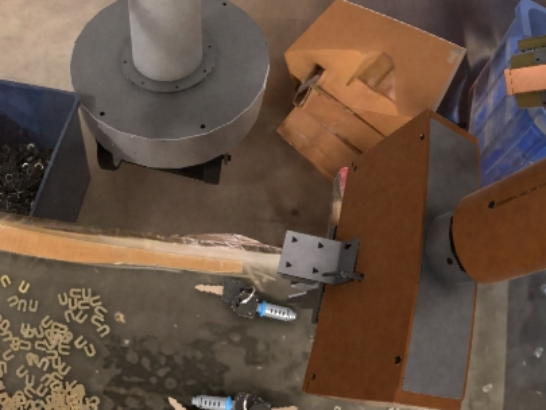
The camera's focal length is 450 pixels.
Question: Measured from the camera, is the spot at (x=194, y=84) farther than the orange-tan box near (x=341, y=124)? Return JSON.
Answer: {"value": false}

Question: Give me the range from the camera to the spot at (x=499, y=304). Use centimetres. Return JSON.
Answer: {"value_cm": 47.6}

Question: Tell me which of the spot at (x=166, y=136) and the spot at (x=260, y=304) sits nearer to the lens. Return JSON.
Answer: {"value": "spot at (x=260, y=304)"}

Question: Which sits in front relative to the camera, the spot at (x=344, y=96) or the spot at (x=12, y=370)? Return JSON.
Answer: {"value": "spot at (x=12, y=370)"}

Question: What is the Euclidean distance between the spot at (x=506, y=223) and the orange-tan box near (x=341, y=124)? Use centimetres. Return JSON.
Answer: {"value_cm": 116.1}

